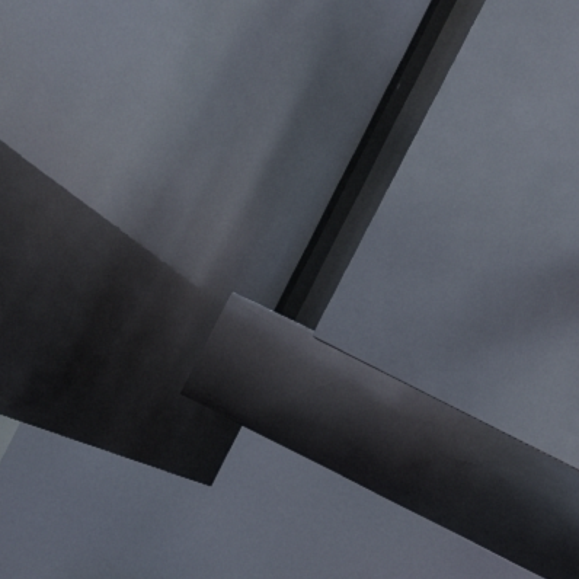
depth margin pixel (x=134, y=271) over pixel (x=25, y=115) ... 0.4m
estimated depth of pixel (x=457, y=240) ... 2.0m
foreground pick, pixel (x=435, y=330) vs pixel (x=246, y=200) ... pixel (x=435, y=330)
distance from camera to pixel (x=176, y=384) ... 2.4m
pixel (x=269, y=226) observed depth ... 2.5m
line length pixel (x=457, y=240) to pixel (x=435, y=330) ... 0.1m
